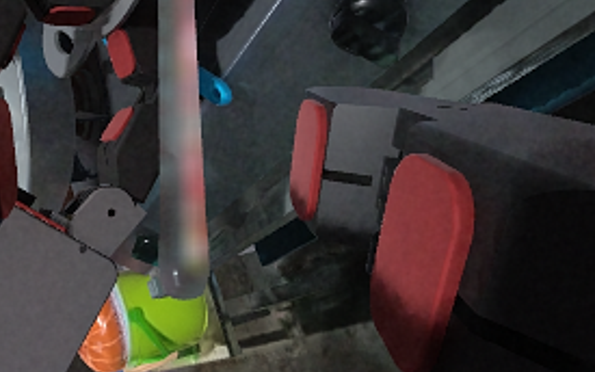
Estimate the true distance between the spot at x=249, y=174 and the spot at x=405, y=251. Answer in a sentence.

In the real scene, the spot at x=249, y=174 and the spot at x=405, y=251 are separated by 0.412 m, point to point.

Straight-line distance, the spot at x=388, y=226 to the stove knob @ x=375, y=33? Answer in a sentence.

The actual distance between the spot at x=388, y=226 and the stove knob @ x=375, y=33 is close to 0.254 m.

The metal spatula @ x=176, y=1 is how far from the camera? Answer in a sentence.

The camera is separated from the metal spatula @ x=176, y=1 by 0.164 m.

Any idea how far the metal spatula @ x=176, y=1 is from the spot at x=46, y=200? Answer in a sentence.

The real-world distance between the metal spatula @ x=176, y=1 and the spot at x=46, y=200 is approximately 0.421 m.

What's the extra depth of the spot at x=46, y=200 beyond the stove knob @ x=375, y=33? Answer in a sentence.

Relative to the camera, the spot at x=46, y=200 is deeper than the stove knob @ x=375, y=33 by 0.167 m.

what depth is the spot at x=249, y=174 at
Answer in a sentence.

The camera sees the spot at x=249, y=174 at a depth of 0.496 m.

Which of these two is further from the camera: the spot at x=388, y=226, the spot at x=234, y=107? Answer in a sentence.

Of the pair the spot at x=388, y=226 and the spot at x=234, y=107, the one farther out is the spot at x=234, y=107.

Does the spot at x=288, y=133 fall at a range of less than 0.8 m from the camera? Write 1 for yes and 0 for no.

1

